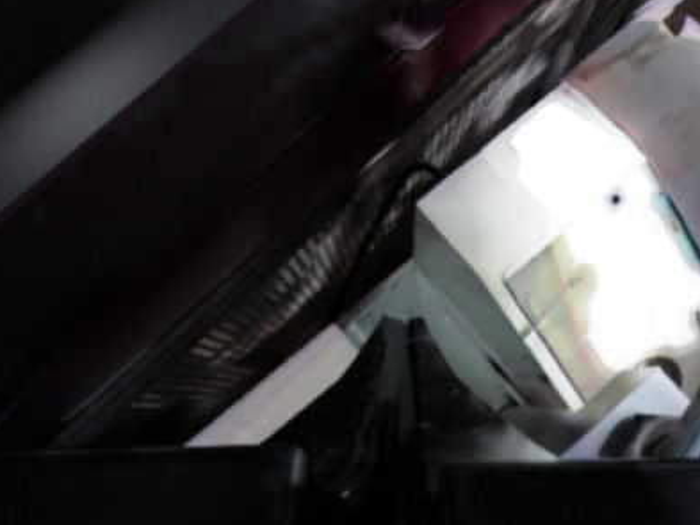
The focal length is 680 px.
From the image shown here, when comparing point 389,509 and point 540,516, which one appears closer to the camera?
point 540,516

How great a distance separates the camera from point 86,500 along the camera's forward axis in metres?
0.033

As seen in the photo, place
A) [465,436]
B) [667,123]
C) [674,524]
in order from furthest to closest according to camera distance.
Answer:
[667,123] → [465,436] → [674,524]

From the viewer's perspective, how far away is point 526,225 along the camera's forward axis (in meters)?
0.361

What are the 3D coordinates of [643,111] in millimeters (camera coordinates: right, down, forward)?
(164, -84, 364)

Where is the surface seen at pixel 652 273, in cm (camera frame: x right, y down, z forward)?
(18.0, 0.6, 38.8)

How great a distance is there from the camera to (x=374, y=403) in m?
0.096

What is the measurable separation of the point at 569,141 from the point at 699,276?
0.124m

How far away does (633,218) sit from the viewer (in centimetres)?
37.5

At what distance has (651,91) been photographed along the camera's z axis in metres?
0.366

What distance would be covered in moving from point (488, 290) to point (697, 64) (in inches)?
6.91

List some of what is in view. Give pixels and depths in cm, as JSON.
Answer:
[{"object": "black cable", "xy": [406, 173], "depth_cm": 51.7}]

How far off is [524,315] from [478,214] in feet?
0.206

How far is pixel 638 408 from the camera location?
0.208m

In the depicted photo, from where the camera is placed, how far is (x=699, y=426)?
0.417ft

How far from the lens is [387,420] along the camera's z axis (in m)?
0.092

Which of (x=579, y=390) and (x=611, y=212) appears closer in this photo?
(x=611, y=212)

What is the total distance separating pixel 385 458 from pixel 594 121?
32.7 cm
